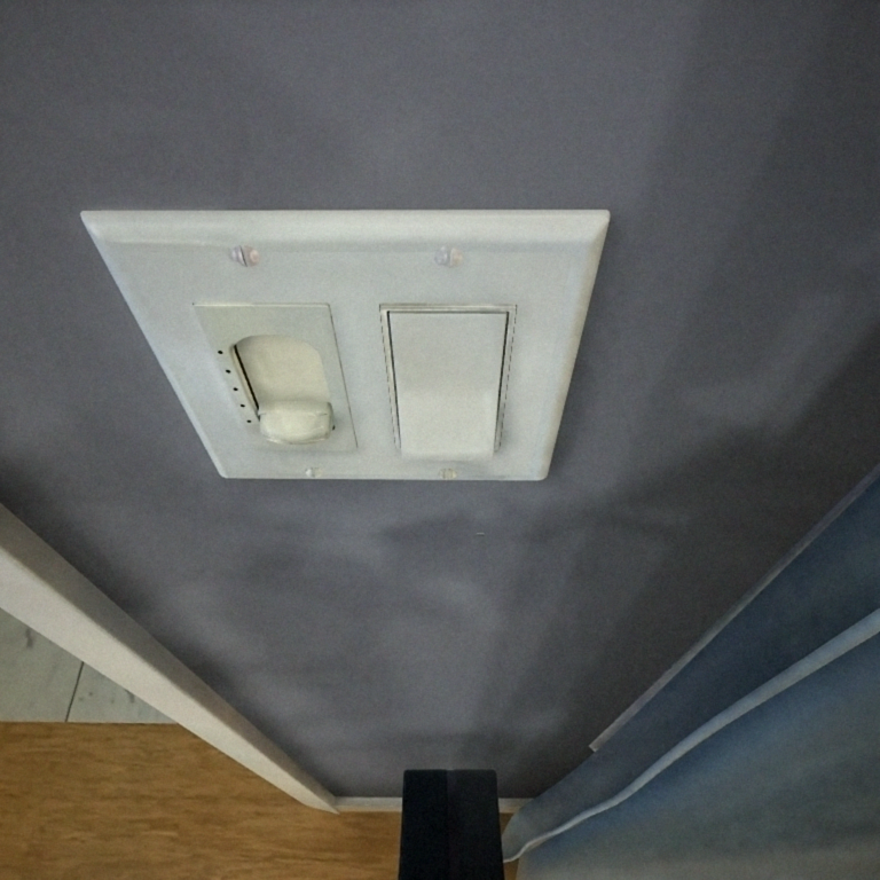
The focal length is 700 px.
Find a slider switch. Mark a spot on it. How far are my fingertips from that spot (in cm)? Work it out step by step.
Where the fingertips would meet: pixel (450, 825), depth ≈ 9.3 cm
Slider switch: pixel (312, 429), depth ≈ 20.6 cm
Ahead = object depth - fingertip depth = 20.6 - 9.3 = 11.3 cm
Right of the fingertips ≈ -3.9 cm
Down from the fingertips ≈ -5.4 cm
Distance = sqrt(ahead^2 + right^2 + down^2) = sqrt(11.3^2 + (-3.9)^2 + (-5.4)^2) = 13.1 cm
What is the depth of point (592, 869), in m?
0.491
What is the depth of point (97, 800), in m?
1.186
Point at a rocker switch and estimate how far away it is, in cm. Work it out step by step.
Location: (433, 419)
Opposite edges: (396, 385), (499, 385)
Size in the image = 499 - 396 = 103 px
Real size ≈ 2.9 cm
Distance from the camera = focal length * real size / size in the image = 700 * 2.9 / 103 = 19.7 cm
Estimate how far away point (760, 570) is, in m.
0.320
